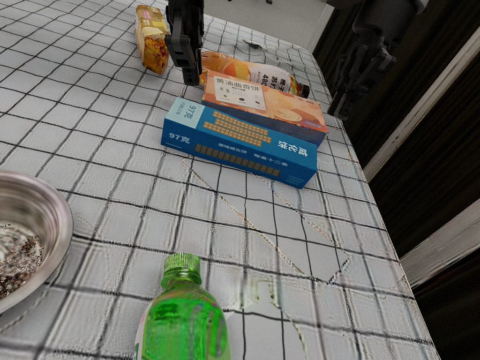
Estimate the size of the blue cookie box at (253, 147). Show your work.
True span ≈ 20.3 cm
Opposite edges: (164, 118), (317, 169)
Span in pixels = √((317 - 164)² + (169 - 118)²) = 161 px
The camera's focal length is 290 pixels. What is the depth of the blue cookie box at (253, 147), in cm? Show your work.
Depth = focal length · true span / span in pixels = 290 · 20.3 / 161 = 36.6 cm
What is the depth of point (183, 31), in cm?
35.0
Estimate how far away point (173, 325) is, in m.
0.19
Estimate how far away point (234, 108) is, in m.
0.42
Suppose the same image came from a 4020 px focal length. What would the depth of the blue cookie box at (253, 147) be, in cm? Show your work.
Depth = focal length · true span / span in pixels = 4020 · 20.3 / 161 = 506.9 cm
